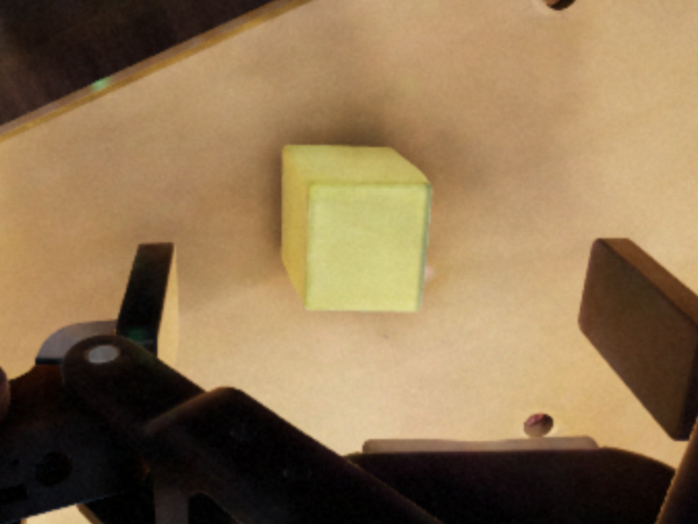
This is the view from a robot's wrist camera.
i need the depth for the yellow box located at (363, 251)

0.177 m

